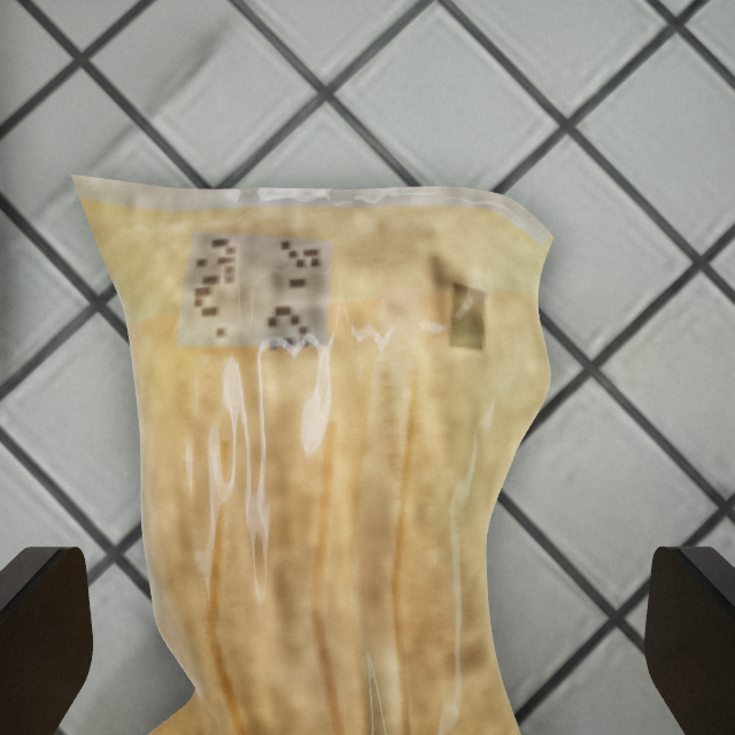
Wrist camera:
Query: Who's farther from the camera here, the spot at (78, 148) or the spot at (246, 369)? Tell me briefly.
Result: It would be the spot at (78, 148).
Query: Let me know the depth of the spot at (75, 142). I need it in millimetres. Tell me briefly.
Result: Close to 164 millimeters.
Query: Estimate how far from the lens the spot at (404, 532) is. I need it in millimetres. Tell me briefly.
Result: Roughly 130 millimeters.
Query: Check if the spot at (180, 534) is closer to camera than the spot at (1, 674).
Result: No
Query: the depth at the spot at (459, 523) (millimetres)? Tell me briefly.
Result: Roughly 132 millimeters from the viewpoint.
